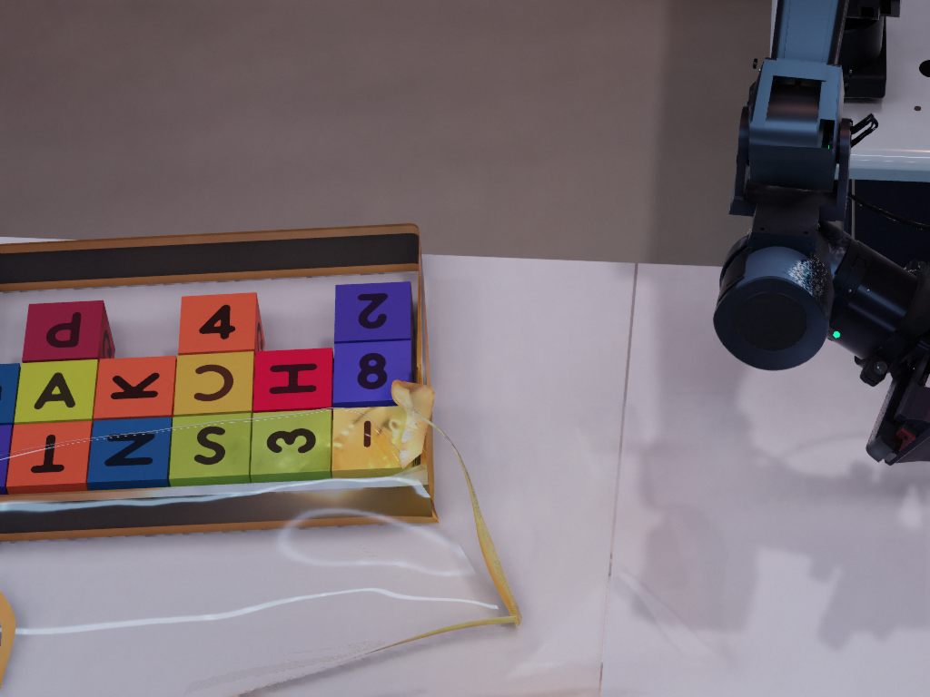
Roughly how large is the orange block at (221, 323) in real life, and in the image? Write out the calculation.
Real size ≈ 5.5 cm
Edges: (179, 323), (261, 323)
Size in pixels = 261 - 179 = 82 px
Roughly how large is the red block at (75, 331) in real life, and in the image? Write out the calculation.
Real size ≈ 5.7 cm
Edges: (25, 332), (110, 331)
Size in pixels = sqrt((110 - 25)^2 + (332 - 331)^2) = 85 px
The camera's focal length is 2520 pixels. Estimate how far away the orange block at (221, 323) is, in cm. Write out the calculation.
Depth = focal length * real size / size in pixels = 2520 * 5.5 / 82 = 169.0 cm
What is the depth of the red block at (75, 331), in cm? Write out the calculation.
Depth = focal length * real size / size in pixels = 2520 * 5.7 / 85 = 169.0 cm
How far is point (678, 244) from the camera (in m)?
2.742
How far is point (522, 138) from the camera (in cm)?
286.2
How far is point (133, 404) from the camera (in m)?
1.589
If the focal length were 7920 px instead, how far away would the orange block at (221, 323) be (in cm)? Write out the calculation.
Depth = focal length * real size / size in pixels = 7920 * 5.5 / 82 = 531.2 cm
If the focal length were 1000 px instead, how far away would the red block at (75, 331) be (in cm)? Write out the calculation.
Depth = focal length * real size / size in pixels = 1000 * 5.7 / 85 = 67.1 cm
